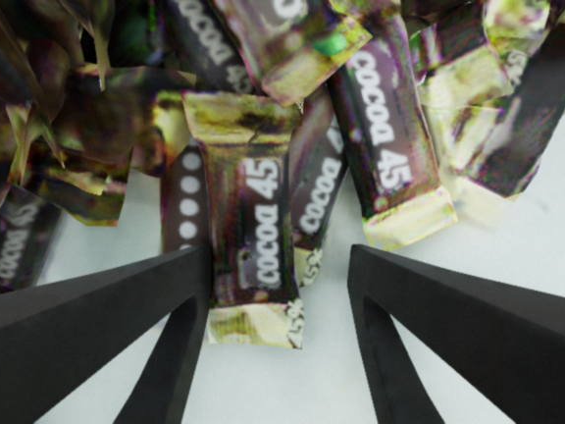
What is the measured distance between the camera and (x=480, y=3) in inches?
2.60

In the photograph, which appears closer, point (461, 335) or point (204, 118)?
point (461, 335)

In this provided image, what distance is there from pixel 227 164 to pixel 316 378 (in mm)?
68

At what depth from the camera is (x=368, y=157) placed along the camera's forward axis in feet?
0.209

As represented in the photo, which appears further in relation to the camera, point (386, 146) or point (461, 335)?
point (386, 146)

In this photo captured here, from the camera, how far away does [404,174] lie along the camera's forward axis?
0.216ft

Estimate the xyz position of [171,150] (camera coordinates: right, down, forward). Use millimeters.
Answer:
(-29, -16, 70)

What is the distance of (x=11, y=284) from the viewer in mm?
74

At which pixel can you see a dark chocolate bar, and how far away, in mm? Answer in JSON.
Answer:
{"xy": [254, 283], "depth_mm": 70}

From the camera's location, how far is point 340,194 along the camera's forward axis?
0.261 ft

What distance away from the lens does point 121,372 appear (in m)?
0.082

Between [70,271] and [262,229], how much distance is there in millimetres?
63

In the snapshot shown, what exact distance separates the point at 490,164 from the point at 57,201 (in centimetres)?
11.6

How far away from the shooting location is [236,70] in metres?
0.066

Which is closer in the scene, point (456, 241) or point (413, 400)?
point (413, 400)

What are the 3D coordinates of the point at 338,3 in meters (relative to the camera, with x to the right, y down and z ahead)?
(0.013, -0.049, 0.063)

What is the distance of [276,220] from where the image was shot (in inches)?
2.61

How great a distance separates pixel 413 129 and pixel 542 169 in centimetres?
4.8
